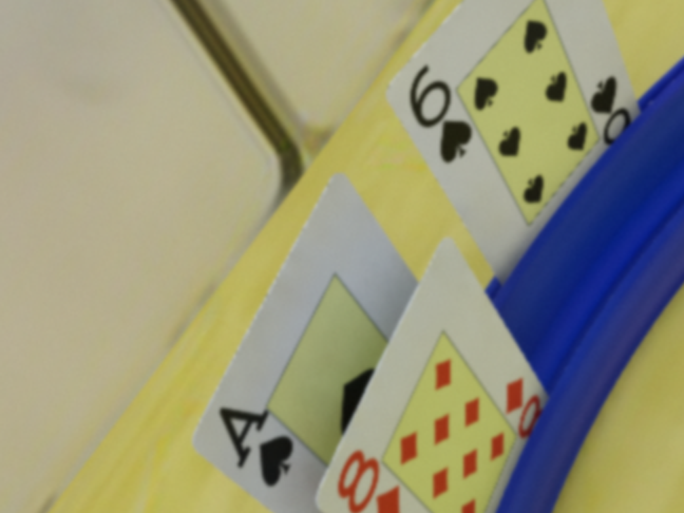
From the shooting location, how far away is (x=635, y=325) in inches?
12.05

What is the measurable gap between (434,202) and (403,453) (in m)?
0.142

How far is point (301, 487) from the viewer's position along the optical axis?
24.2 cm

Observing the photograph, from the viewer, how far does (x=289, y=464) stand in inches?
9.32

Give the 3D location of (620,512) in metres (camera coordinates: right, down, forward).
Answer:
(0.071, 0.065, 0.285)

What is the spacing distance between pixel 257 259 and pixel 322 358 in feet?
0.513

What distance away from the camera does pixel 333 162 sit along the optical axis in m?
0.403

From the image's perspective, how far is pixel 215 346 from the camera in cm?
37.9

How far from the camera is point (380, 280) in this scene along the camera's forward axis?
9.96 inches

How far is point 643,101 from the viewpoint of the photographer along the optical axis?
12.12 inches

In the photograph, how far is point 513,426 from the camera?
0.287 metres

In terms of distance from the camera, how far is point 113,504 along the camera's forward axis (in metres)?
0.362

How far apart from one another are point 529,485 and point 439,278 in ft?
0.251

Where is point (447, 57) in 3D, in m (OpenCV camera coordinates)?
(0.023, -0.043, 0.247)

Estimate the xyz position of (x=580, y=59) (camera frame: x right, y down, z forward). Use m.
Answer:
(0.059, -0.049, 0.279)
